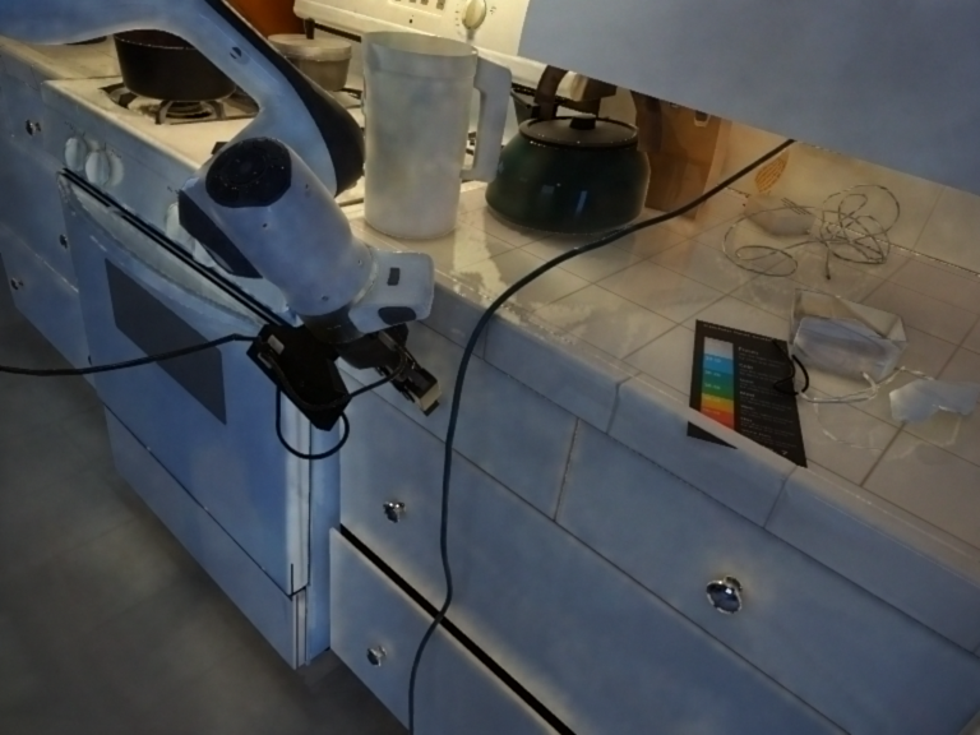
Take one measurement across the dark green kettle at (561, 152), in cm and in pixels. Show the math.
Actual size ≈ 18.3 cm
Edge pixels: (510, 139), (649, 174)
Size in the image = √((649 - 510)² + (174 - 139)²) = 143 px
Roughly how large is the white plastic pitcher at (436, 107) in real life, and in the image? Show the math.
Actual size ≈ 23.3 cm
Edge pixels: (436, 35), (436, 237)
Size in the image = 237 - 35 = 202 px
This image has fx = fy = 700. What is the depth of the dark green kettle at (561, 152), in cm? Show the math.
Distance from the camera = focal length · actual size / size in the image = 700 · 18.3 / 143 = 89.6 cm
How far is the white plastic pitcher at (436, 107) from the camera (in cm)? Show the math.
Distance from the camera = focal length · actual size / size in the image = 700 · 23.3 / 202 = 80.7 cm
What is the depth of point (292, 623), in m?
1.22
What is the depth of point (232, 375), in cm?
104.3
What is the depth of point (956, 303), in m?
0.87
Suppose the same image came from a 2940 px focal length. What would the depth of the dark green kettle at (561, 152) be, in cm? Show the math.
Distance from the camera = focal length · actual size / size in the image = 2940 · 18.3 / 143 = 376.2 cm
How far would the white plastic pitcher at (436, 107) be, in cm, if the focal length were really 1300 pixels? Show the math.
Distance from the camera = focal length · actual size / size in the image = 1300 · 23.3 / 202 = 150.0 cm
